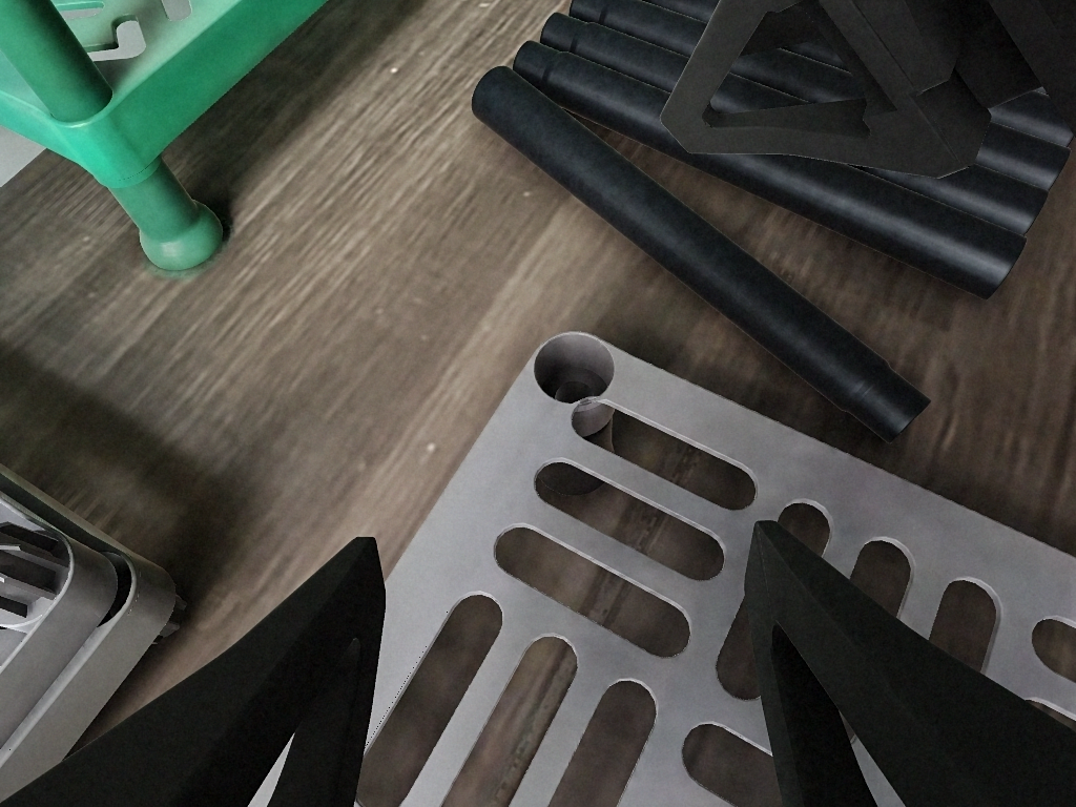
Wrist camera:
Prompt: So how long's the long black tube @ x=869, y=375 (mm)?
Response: around 208 millimeters

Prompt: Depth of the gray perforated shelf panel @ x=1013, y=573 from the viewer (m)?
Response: around 0.169 meters

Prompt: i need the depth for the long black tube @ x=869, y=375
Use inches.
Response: around 9.4 inches

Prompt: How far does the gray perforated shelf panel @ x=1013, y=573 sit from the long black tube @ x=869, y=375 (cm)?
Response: around 8.4 centimeters

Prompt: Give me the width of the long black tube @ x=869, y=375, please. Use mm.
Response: around 22 millimeters

